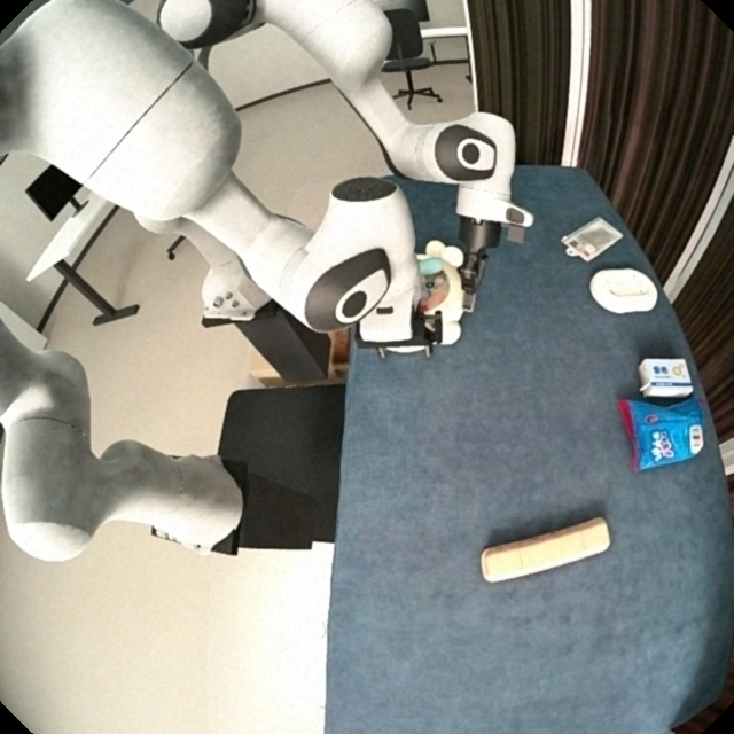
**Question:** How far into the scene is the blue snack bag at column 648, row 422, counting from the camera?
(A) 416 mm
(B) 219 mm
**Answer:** A

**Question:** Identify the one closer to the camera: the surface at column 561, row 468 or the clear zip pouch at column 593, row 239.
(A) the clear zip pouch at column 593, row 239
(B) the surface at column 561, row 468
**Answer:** B

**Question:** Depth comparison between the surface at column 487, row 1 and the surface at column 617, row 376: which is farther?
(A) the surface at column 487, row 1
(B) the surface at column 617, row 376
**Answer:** A

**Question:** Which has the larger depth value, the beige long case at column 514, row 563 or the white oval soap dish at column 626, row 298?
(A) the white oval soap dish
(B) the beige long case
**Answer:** A

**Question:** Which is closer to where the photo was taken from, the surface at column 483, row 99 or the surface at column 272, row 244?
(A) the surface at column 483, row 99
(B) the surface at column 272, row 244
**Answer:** B

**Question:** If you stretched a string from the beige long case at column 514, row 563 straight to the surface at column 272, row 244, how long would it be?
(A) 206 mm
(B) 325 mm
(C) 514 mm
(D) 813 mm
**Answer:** C

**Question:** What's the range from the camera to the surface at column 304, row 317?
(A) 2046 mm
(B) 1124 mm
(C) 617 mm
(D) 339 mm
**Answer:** D

